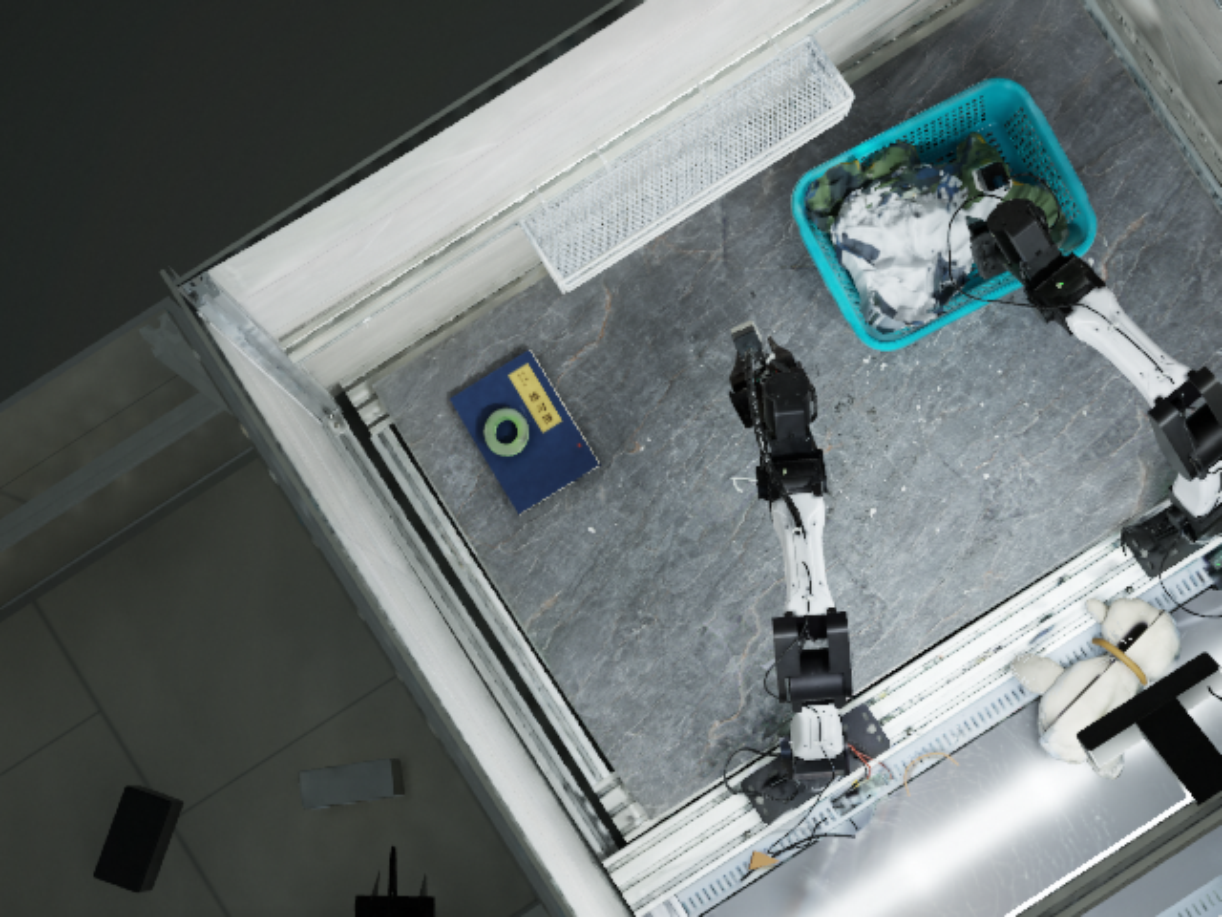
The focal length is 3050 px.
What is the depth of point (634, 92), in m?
3.639
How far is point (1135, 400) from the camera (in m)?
4.129
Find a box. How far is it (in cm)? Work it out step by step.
Pixel: (329, 788)
Opposite edges: (300, 791), (402, 775)
Apparent span = √((402 - 300)² + (791 - 775)²) = 103 px
Real span ≈ 14.4 cm
Depth = focal length × real span / apparent span = 3050 × 14.4 / 103 = 426.4 cm
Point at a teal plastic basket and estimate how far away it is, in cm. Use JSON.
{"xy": [1001, 90], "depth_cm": 408.8}
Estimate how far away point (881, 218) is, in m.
4.063
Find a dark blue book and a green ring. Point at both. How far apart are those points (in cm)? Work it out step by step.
Dark blue book: pixel (560, 440), depth ≈ 413.6 cm
Green ring: pixel (524, 426), depth ≈ 412.8 cm
Difference in the image plane ≈ 5.2 cm
Depth difference = 413.6 - 412.8 = 0.8 cm
Total distance = √(difference in the image plane² + depth difference²) = √(5.2² + 0.8²) = 5.3 cm
